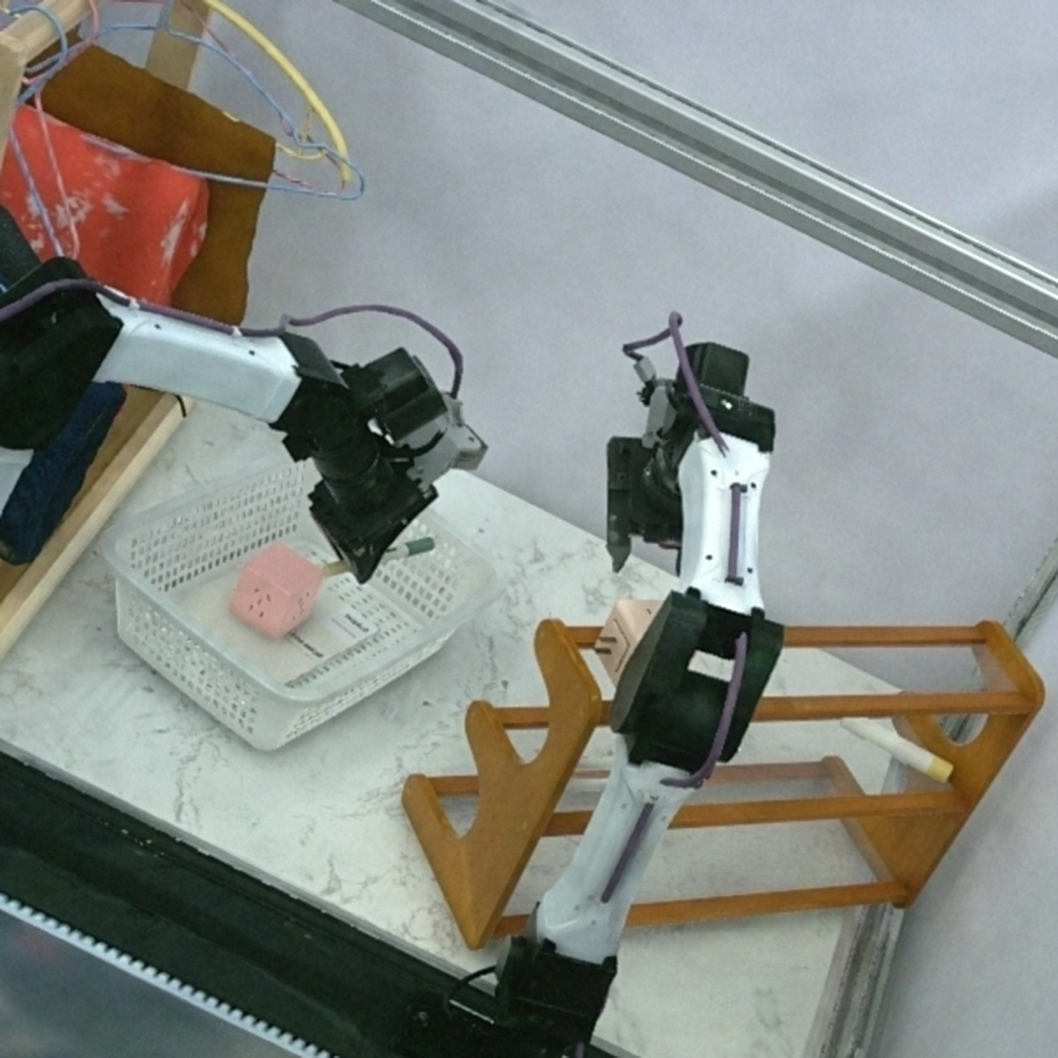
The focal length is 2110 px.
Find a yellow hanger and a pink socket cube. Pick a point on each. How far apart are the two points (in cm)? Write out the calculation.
Yellow hanger: at (330, 127), depth ≈ 199.0 cm
Pink socket cube: at (283, 588), depth ≈ 202.1 cm
Gap in the image plane ≈ 43.8 cm
Depth gap = 202.1 − 199.0 = 3.1 cm
Total distance = √(gap in the image plane² + depth gap²) = √(43.8² + 3.1²) = 43.9 cm
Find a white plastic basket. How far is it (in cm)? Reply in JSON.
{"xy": [371, 674], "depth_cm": 191.9}
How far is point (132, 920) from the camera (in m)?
1.72
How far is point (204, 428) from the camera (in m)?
2.29
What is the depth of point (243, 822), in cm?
185.8
